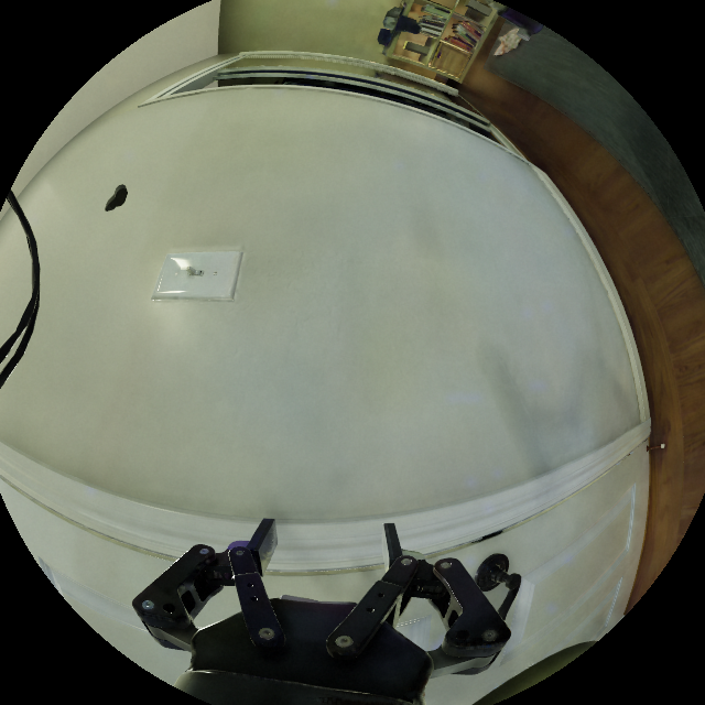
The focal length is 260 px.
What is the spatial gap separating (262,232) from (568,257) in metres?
0.870

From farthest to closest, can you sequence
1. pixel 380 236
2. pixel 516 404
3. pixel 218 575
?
pixel 380 236 > pixel 516 404 > pixel 218 575

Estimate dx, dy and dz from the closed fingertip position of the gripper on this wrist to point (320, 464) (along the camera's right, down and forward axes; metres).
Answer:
(-0.020, 0.004, 0.119)

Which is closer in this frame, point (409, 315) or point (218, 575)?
point (218, 575)

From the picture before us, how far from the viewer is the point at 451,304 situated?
0.381 metres

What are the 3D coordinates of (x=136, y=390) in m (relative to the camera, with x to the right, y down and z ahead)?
(-0.262, 0.046, 0.238)

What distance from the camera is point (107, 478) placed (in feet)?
0.624

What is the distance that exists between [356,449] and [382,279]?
0.773ft

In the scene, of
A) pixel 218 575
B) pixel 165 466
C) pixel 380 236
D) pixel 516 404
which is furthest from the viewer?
pixel 380 236

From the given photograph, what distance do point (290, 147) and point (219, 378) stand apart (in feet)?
1.743

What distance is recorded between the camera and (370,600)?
0.220ft

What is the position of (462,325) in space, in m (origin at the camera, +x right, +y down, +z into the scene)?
(0.166, -0.041, 0.372)

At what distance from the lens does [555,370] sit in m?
0.398

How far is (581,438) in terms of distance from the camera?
1.190 feet

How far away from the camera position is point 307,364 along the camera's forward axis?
0.984ft

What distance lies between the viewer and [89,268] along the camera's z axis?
264mm

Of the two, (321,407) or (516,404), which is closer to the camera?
(321,407)

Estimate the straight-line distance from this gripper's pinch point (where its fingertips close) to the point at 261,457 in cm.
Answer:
13.5

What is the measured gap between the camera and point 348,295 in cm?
34.4

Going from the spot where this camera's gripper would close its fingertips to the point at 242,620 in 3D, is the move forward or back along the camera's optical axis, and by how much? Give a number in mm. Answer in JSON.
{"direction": "back", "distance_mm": 92}

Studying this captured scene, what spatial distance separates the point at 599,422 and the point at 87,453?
92.8cm

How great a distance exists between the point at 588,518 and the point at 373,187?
0.834 meters

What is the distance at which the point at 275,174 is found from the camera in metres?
0.408

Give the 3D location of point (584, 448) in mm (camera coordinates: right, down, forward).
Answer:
(472, 196, 357)

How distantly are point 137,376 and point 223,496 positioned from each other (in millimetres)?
178

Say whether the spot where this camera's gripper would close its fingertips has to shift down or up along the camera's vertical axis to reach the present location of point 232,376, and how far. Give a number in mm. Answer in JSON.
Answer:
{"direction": "up", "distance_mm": 91}

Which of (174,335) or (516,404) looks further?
(516,404)
